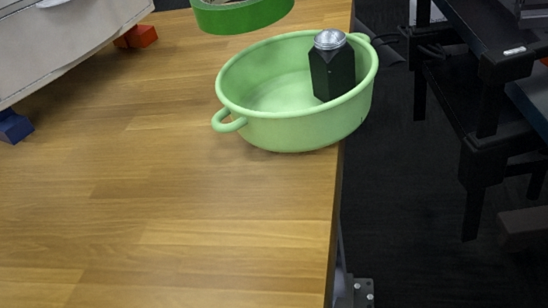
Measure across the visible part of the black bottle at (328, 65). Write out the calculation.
True size: about 4.4 cm
Opposite edges: (310, 68), (355, 61)
Size in the image = sqrt((355 - 310)^2 + (68 - 61)^2) = 46 px
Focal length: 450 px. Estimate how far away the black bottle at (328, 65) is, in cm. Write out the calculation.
Distance = focal length * true size / size in the image = 450 * 4.4 / 46 = 43.0 cm
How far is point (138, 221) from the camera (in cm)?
39.1
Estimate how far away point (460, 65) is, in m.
0.63
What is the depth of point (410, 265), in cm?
114.5
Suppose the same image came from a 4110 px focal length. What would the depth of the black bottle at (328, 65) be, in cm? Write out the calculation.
Distance = focal length * true size / size in the image = 4110 * 4.4 / 46 = 393.1 cm
